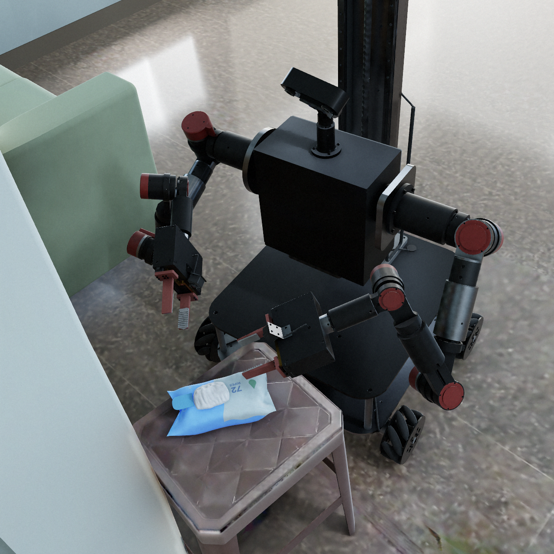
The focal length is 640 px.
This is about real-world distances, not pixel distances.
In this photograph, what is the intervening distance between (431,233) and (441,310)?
16.9cm

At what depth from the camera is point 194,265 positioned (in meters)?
1.30

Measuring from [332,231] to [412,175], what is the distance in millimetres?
216

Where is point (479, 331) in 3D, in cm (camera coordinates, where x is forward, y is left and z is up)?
(198.8, -62.9, -17.0)

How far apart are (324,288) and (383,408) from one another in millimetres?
368

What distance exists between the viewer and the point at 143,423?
4.309 ft

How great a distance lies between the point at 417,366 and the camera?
49.09 inches

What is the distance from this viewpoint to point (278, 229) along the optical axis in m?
1.59

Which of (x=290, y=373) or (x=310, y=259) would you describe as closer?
(x=290, y=373)

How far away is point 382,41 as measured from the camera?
4.624ft

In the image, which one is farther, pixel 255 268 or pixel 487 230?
pixel 255 268

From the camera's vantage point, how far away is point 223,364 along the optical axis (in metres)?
1.40

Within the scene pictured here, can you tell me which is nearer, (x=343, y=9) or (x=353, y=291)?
(x=343, y=9)

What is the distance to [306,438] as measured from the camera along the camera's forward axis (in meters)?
1.26

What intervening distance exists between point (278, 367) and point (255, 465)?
0.22 metres

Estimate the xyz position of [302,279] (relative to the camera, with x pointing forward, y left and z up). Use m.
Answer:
(1.850, -0.073, -0.007)

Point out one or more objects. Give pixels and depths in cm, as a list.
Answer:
- white wet wipe (211,392): 126.5 cm

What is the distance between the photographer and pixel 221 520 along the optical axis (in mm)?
1160
